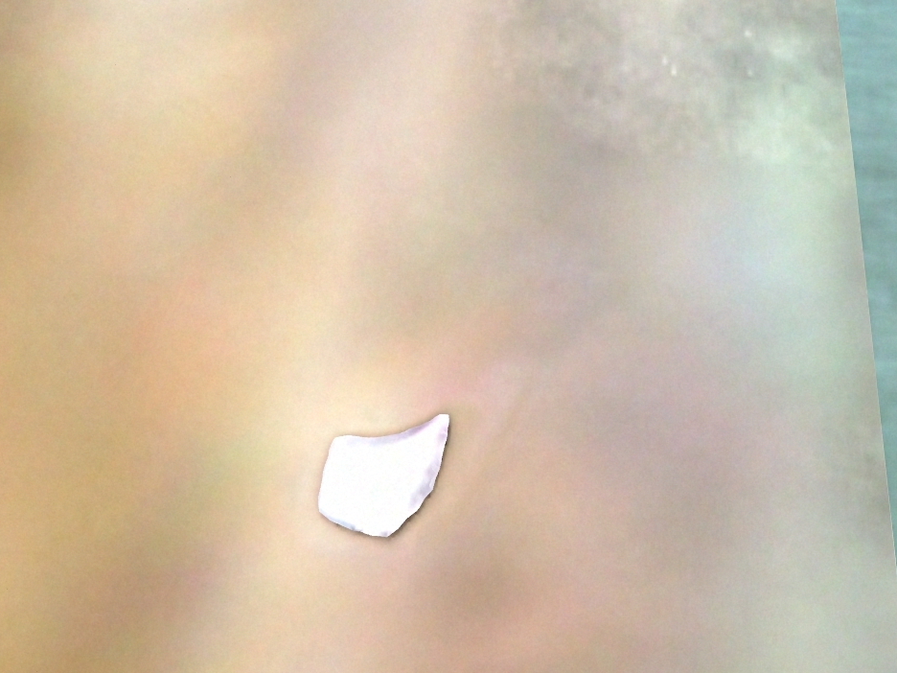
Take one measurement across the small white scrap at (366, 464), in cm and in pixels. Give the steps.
True size: about 9.3 cm
Opposite edges: (328, 455), (434, 481)
Apparent size = sqrt((434 - 328)^2 + (481 - 455)^2) = 109 px
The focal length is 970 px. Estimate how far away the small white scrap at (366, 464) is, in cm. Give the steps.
Depth = focal length * true size / apparent size = 970 * 9.3 / 109 = 82.8 cm
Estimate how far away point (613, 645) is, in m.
0.77
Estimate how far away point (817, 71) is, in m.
1.00
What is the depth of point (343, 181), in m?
0.95
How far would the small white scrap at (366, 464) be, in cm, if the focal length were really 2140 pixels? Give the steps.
Depth = focal length * true size / apparent size = 2140 * 9.3 / 109 = 182.6 cm
